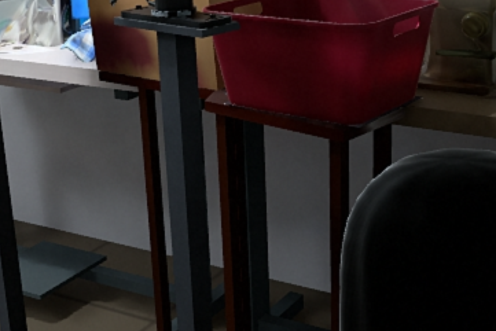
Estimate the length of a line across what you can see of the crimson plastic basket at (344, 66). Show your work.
Actual size ≈ 36.8 cm
Edge pixels: (216, 50), (421, 64)
Size in the image = √((421 - 216)² + (64 - 50)²) = 205 px
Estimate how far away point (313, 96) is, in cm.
152.9
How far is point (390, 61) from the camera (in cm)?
152.4
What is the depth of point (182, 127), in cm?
149.4
